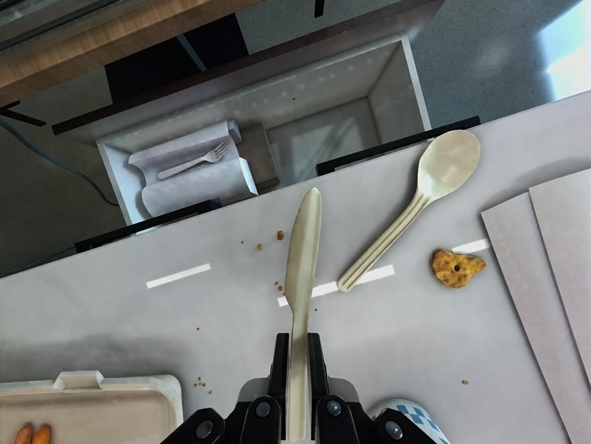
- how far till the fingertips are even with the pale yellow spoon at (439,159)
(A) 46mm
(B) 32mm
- A
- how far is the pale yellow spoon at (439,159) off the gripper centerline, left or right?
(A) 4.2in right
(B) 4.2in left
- A
